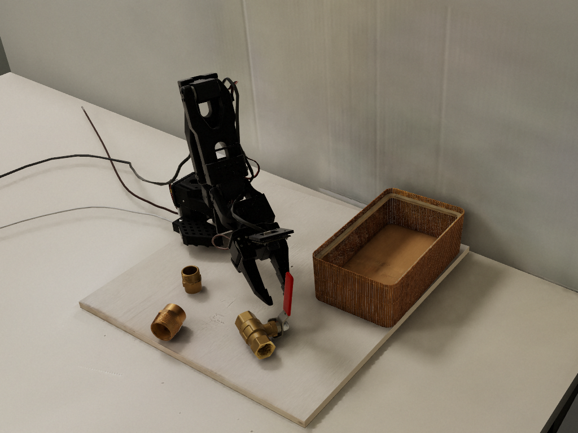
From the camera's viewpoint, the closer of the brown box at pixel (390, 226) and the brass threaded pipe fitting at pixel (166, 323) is the brass threaded pipe fitting.
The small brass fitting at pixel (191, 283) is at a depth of 96.4 centimeters.
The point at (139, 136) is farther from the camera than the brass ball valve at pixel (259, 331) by 56.2 centimeters.
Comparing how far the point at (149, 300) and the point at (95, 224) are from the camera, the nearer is the point at (149, 300).
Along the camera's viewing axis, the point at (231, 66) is 119.7 centimeters out.
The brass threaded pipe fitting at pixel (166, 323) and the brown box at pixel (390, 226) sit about 37.0 centimeters from each other.
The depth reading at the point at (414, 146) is 100.7 centimeters.
